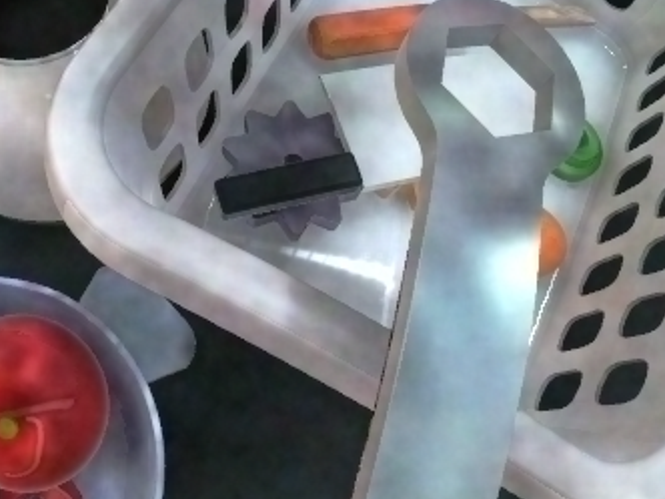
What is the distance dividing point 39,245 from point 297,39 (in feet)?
0.47

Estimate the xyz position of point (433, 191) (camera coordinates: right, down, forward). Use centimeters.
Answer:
(1.7, -1.0, 11.9)

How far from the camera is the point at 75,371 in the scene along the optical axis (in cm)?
20.0

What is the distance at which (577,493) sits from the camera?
0.16 meters

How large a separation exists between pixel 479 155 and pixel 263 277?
61 mm

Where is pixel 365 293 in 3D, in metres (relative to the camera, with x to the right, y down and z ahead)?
(0.013, 0.017, 0.278)

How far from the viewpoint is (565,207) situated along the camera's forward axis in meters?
0.31

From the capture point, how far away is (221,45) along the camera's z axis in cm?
23.0

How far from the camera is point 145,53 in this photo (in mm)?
182

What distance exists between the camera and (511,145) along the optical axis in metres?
0.13

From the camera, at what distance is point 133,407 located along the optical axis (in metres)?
0.23

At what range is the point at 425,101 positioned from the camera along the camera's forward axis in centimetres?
12.5

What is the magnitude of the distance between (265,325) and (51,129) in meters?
0.07

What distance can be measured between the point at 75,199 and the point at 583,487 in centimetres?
14.0
